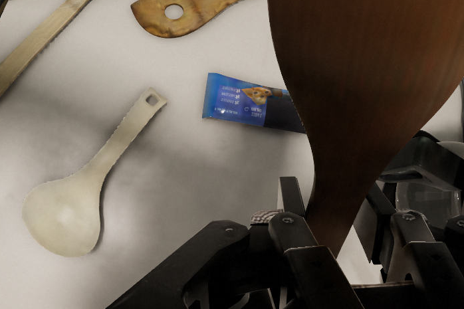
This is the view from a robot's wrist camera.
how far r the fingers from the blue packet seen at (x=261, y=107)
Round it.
10 in
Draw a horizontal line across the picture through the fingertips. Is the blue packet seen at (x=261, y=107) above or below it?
above
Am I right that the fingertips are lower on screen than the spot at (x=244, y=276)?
no
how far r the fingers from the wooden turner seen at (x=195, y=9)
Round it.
12 in
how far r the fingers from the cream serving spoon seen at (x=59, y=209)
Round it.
11 in
